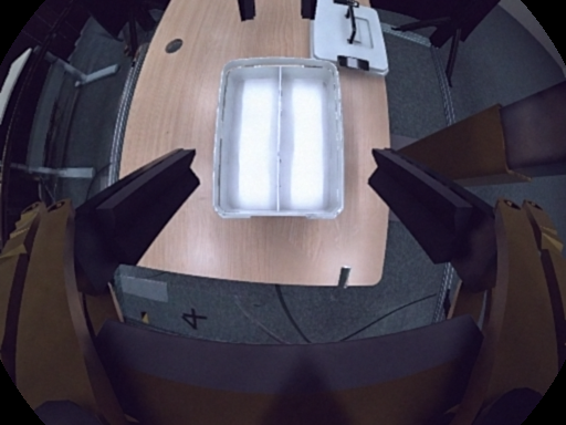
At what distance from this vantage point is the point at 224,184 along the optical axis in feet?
0.989

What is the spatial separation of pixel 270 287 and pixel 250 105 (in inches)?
35.75

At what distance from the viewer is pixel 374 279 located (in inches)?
16.31

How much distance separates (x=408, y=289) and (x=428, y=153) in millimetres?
814

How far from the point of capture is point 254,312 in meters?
1.049

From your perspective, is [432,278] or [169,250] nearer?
[169,250]

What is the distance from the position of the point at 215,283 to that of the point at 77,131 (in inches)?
59.41

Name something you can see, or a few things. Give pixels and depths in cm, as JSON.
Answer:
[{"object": "white storage box", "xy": [217, 152], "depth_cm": 27.2}]

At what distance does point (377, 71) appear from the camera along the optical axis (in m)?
0.381

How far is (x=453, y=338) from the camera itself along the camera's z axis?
0.053 feet

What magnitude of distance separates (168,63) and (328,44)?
378 millimetres

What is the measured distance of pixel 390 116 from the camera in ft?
3.345

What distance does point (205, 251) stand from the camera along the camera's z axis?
1.355ft

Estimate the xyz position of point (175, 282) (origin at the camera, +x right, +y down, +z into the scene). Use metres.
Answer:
(-0.583, 0.380, 1.049)

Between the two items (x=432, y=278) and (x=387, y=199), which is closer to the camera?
(x=387, y=199)

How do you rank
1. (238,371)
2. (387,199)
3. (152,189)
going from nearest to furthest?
(238,371) < (152,189) < (387,199)

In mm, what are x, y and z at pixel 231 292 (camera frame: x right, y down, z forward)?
(-262, 408, 1047)

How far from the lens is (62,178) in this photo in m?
1.043
